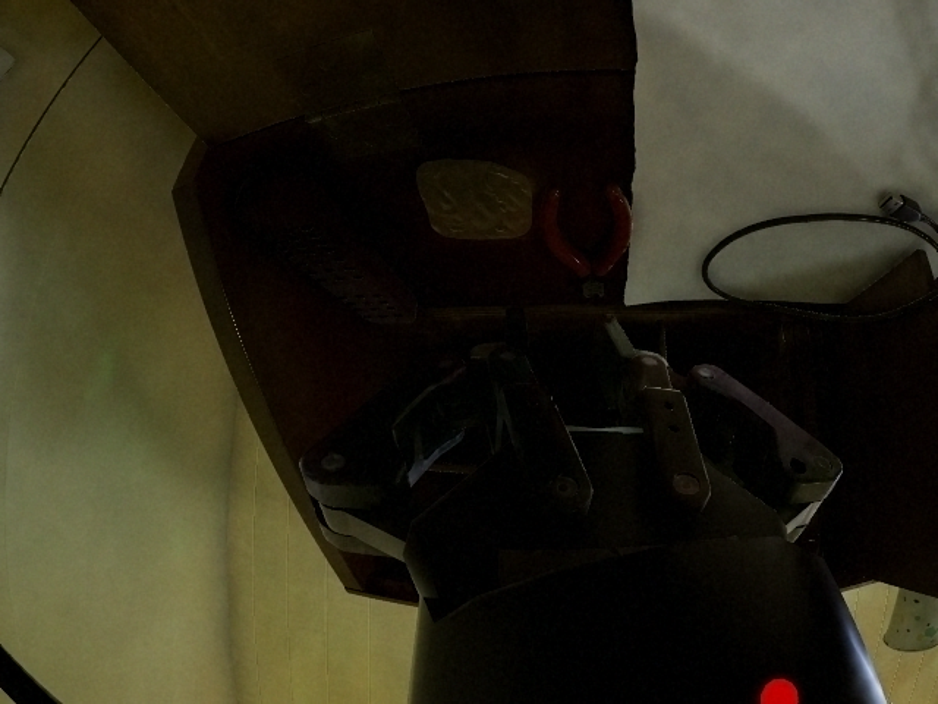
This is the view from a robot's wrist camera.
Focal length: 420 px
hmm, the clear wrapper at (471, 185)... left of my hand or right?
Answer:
My answer: left.
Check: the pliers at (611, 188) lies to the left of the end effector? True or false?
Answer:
False
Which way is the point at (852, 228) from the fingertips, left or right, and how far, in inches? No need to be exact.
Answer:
Looks like 7 inches right.
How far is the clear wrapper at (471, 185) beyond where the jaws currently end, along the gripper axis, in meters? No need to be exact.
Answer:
About 0.04 meters along the axis.
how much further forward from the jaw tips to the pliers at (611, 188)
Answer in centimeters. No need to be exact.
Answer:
Approximately 4 centimeters.
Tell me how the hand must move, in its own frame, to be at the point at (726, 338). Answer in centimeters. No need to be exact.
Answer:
It's 21 centimeters right, 9 centimeters down and 18 centimeters forward.
